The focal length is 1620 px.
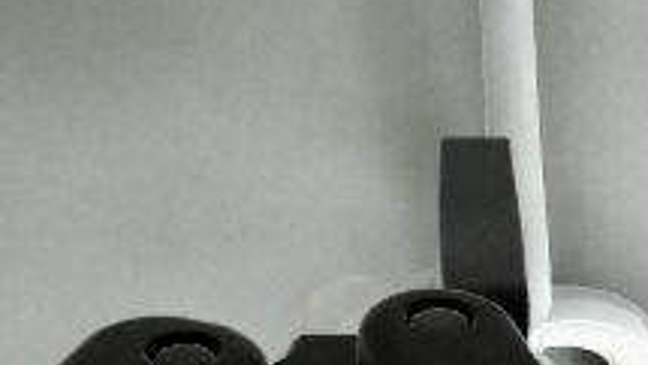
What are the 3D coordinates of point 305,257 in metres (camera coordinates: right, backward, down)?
(-0.003, -0.266, 0.012)

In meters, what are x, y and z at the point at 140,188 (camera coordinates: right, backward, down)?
(-0.029, -0.262, 0.001)

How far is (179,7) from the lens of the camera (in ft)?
0.820

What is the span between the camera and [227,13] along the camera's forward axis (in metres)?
0.250

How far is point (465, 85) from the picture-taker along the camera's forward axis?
25.2 centimetres

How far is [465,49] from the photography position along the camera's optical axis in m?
0.250

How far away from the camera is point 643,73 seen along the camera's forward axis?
25.0 cm

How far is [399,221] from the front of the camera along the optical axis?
26.2cm

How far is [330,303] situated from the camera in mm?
135

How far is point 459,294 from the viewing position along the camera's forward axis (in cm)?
12.4

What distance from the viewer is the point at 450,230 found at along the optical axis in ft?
0.465
